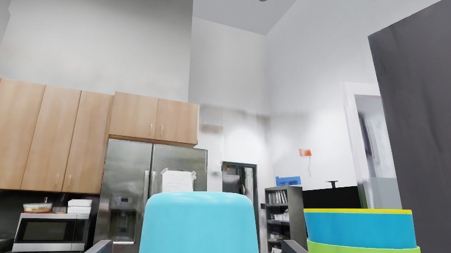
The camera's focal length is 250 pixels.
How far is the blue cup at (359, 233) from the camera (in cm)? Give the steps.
Real span ≈ 3.0 cm
Edges: (359, 247), (360, 209)
Apparent span = √((360 - 359)² + (247 - 209)²) = 38 px
Distance = focal length × real span / apparent span = 250 × 3.0 / 38 = 19.7 cm
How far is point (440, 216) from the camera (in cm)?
69.8
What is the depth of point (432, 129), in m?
0.750
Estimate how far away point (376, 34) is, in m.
0.940
